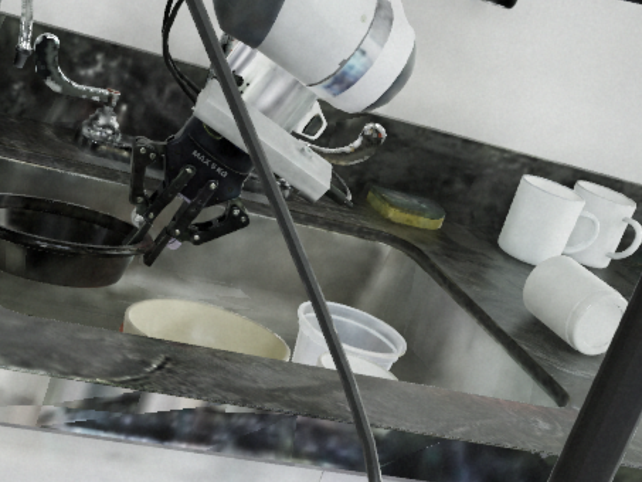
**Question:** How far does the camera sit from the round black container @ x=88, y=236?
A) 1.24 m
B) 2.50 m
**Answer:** A) 1.24 m

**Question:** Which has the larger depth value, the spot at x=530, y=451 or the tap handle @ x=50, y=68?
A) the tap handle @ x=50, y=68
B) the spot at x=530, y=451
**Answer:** A) the tap handle @ x=50, y=68

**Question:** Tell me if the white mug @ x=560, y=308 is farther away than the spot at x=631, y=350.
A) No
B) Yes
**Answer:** B) Yes

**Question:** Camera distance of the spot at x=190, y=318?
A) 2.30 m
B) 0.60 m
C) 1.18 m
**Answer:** C) 1.18 m

